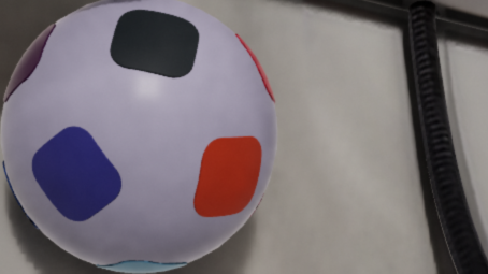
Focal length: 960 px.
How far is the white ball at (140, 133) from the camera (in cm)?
21.9
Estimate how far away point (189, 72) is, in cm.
20.6
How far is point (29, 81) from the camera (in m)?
0.21
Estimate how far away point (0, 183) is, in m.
0.25
